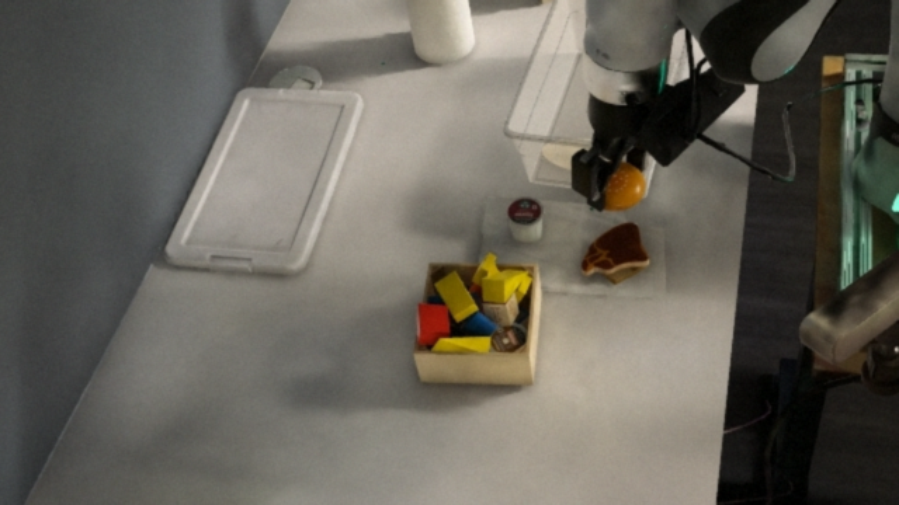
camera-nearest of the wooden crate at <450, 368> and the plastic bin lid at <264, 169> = The wooden crate.
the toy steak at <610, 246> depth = 1.3 m.
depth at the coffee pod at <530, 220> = 1.3 m.
